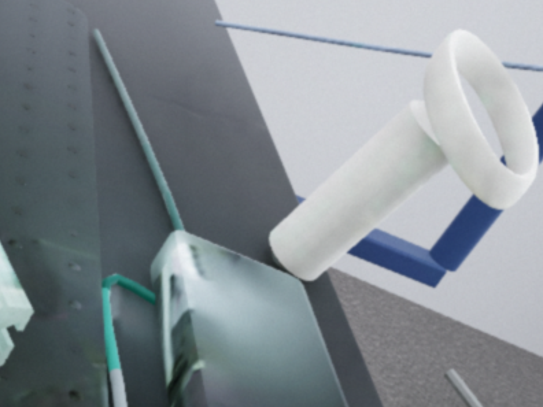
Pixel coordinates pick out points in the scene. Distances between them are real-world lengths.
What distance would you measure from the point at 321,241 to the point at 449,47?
4.76 inches

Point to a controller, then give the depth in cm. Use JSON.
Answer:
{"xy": [347, 222], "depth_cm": 47.7}

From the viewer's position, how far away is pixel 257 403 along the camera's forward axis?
1.098 ft

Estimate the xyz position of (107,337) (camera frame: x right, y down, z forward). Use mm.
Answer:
(-63, 52, 356)

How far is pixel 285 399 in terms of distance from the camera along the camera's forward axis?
1.140 feet

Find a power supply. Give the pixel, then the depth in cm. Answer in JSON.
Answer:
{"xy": [222, 321], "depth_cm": 36.9}

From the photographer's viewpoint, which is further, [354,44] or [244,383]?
[354,44]

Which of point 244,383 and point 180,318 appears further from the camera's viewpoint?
point 180,318

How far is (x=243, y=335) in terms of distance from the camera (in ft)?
1.21

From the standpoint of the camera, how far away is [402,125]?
17.95 inches

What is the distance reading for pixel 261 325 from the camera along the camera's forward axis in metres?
0.38

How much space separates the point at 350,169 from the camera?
18.66 inches

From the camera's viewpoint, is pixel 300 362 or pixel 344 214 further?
pixel 344 214

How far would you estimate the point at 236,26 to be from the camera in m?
0.75

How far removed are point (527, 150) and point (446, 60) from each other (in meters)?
0.08

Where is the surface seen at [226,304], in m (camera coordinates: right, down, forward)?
(-0.018, 0.042, 0.382)

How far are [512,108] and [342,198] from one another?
0.10m

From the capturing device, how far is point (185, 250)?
40.2 centimetres

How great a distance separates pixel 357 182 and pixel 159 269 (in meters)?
0.12
